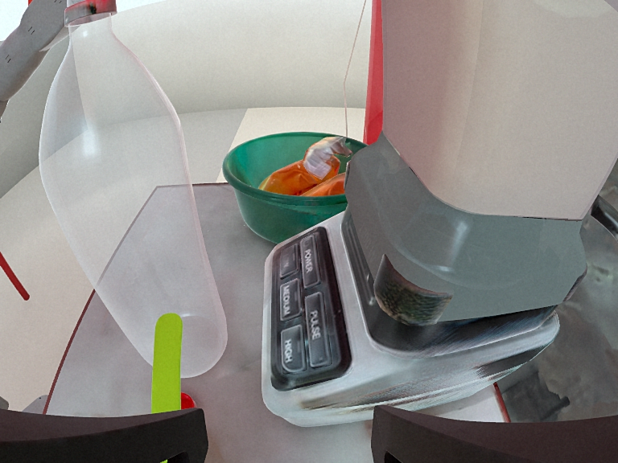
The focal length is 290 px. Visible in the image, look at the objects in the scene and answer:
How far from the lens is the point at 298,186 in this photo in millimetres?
477

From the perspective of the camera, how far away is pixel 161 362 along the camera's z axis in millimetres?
149

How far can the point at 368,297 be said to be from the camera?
178 mm

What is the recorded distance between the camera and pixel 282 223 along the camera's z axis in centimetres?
39.4

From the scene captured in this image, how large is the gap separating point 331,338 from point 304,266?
0.07 metres

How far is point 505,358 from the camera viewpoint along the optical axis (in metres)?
0.15

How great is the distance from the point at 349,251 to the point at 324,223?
0.06 meters

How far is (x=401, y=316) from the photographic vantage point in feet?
0.42

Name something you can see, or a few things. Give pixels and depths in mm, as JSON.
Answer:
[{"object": "green strainer", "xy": [171, 377], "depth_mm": 142}, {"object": "empty clear plastic bottle", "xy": [131, 207], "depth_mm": 138}]

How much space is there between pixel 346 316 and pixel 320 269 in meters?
0.05

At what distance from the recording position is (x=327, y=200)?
0.35 m

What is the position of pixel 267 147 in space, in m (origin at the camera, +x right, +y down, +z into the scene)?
(-0.078, -0.159, 0.538)

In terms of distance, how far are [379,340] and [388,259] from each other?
0.06m

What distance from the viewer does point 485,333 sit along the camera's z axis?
14.2 centimetres

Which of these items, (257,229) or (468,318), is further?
(257,229)

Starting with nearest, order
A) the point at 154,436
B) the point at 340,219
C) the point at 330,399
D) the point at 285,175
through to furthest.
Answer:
the point at 154,436 < the point at 330,399 < the point at 340,219 < the point at 285,175

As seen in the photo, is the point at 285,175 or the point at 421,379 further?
the point at 285,175

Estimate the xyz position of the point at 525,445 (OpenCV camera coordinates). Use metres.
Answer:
(0.022, 0.022, 0.019)
